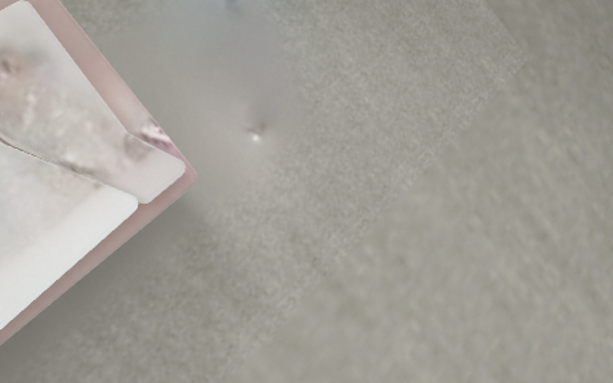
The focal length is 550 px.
Query: depth of pixel [20, 42]
Use mm.
Result: roughly 447 mm
Query: What distance is pixel [89, 164] from the camera at (mm)?
Result: roughly 455 mm
Query: What's the depth to pixel [98, 143] (mm)?
Result: roughly 461 mm
Query: Which is nearer in depth, pixel [38, 194] or pixel [155, 210]?
Result: pixel [38, 194]
Query: Report the point-to-point distance between pixel [82, 91] and pixel [20, 42]. Use mm.
Result: roughly 65 mm
Query: What's the z-distance of pixel [82, 91] from the camera (mm)?
Result: roughly 463 mm
